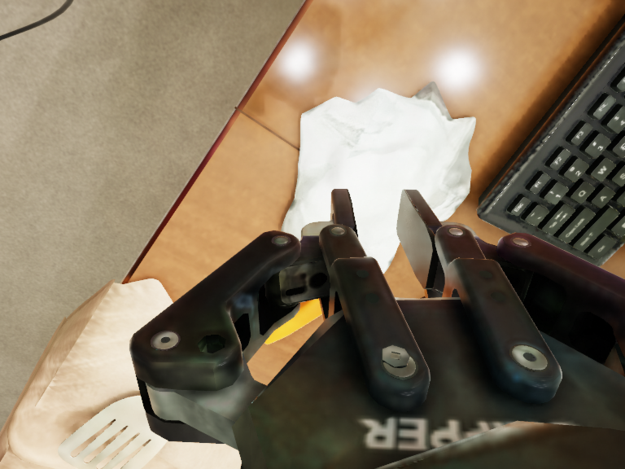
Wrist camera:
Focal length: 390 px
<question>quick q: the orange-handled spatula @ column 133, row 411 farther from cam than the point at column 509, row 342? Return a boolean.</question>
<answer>True</answer>
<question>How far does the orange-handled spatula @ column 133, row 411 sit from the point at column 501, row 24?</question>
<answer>About 16.5 inches.</answer>
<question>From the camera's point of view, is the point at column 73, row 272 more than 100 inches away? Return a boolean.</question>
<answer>False</answer>
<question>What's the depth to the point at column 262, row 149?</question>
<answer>About 10.3 inches.</answer>
